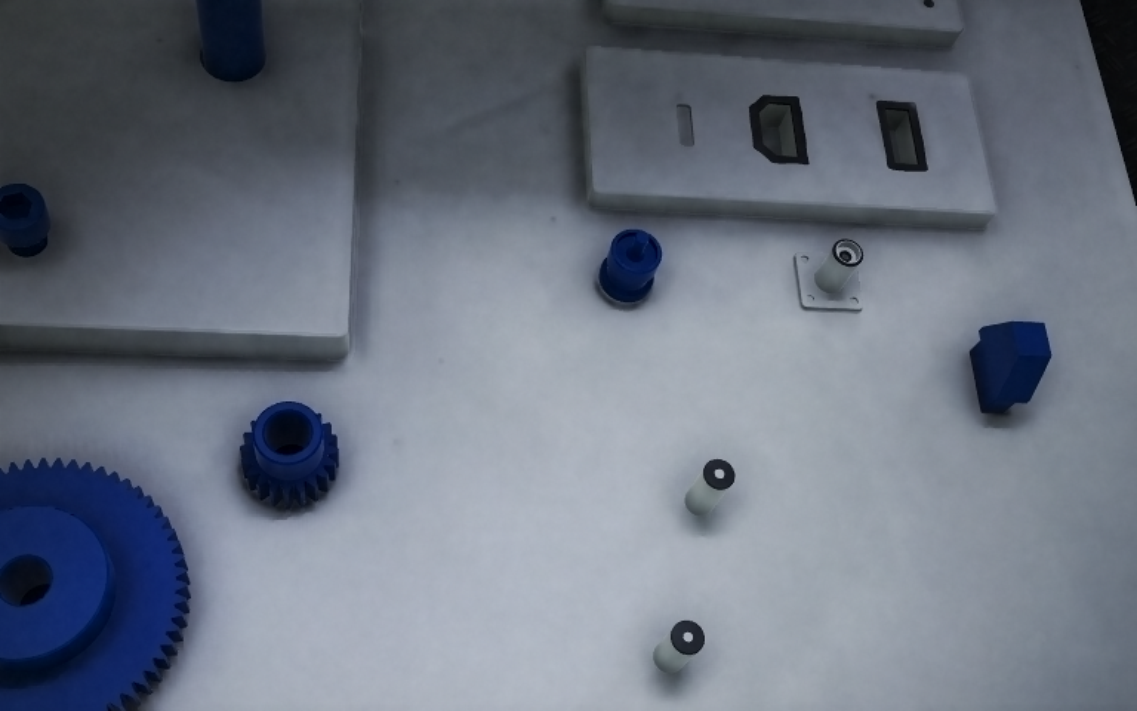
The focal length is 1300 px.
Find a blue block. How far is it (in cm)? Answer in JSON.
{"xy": [1005, 353], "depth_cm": 33.1}
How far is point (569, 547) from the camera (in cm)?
31.0
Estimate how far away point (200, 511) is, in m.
0.300
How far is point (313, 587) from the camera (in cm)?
29.6
